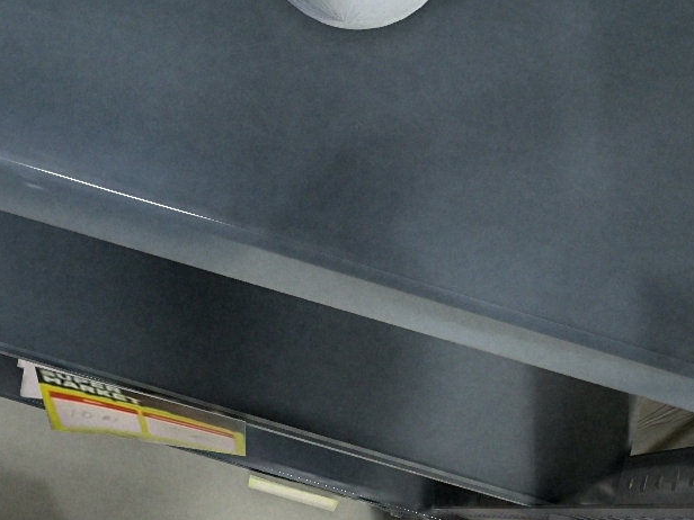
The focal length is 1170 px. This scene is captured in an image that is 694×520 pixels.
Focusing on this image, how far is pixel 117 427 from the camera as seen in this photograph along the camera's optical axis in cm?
59.7

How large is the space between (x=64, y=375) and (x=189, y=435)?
7.4 cm

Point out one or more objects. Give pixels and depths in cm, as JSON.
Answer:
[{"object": "price card", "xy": [71, 414], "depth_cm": 59.2}]

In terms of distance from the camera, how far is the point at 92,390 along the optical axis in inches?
22.03

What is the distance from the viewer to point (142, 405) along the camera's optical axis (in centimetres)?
56.3

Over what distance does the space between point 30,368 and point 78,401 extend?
277 mm

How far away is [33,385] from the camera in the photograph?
2.735 feet

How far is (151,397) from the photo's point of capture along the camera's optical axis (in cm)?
55.0

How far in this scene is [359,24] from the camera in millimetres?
171

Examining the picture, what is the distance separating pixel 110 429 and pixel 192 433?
0.046m

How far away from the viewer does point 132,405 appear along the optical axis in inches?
22.28

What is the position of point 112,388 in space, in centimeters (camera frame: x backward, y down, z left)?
(-55.2, 6.1, 11.1)

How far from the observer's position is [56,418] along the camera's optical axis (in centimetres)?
59.8

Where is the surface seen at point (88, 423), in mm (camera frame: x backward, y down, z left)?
(-599, 84, 132)
